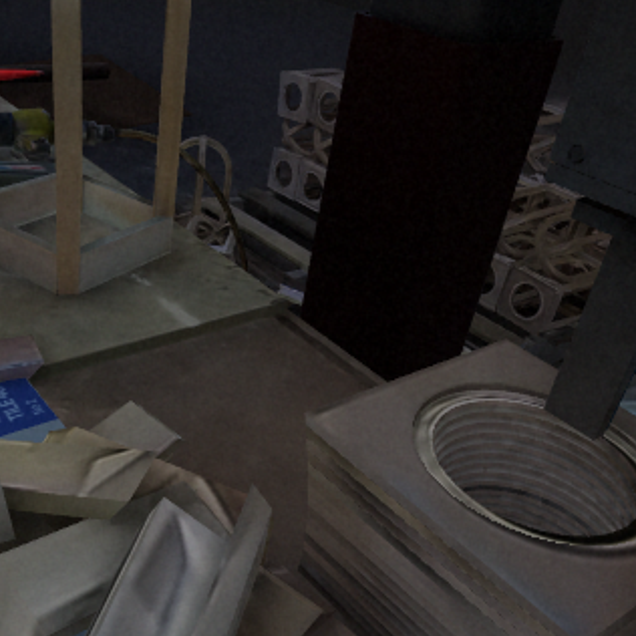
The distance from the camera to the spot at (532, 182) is 2100 millimeters.
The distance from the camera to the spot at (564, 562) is 258 millimeters.
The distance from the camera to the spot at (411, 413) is 316 millimeters.
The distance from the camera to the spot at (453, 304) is 826 millimeters.
